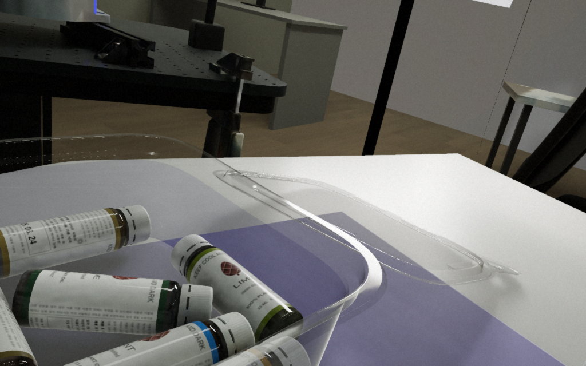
**Question:** does the spot at pixel (22, 261) sit closer to the lens than the spot at pixel (10, 317) does
**Answer:** no

**Question:** Say which is nearer to the lens: the bottle at (156, 315) or the spot at pixel (558, 130).
**Answer:** the bottle at (156, 315)

**Question:** How far is the spot at pixel (274, 316) located from the bottle at (156, 315)?
**Answer:** 4.9cm

**Question:** Between the spot at pixel (558, 156) and the spot at pixel (155, 324), which is nearer the lens?
**Answer:** the spot at pixel (155, 324)

**Question:** What depth does the camera see the spot at pixel (274, 316) at?
**Answer:** 20.1cm

**Question:** Tell me if the spot at pixel (395, 332) is nearer to the camera than 20cm.
**Answer:** no

**Question:** Between the spot at pixel (155, 324) and the spot at pixel (22, 261), what's the distance?
**Answer:** 7.5cm

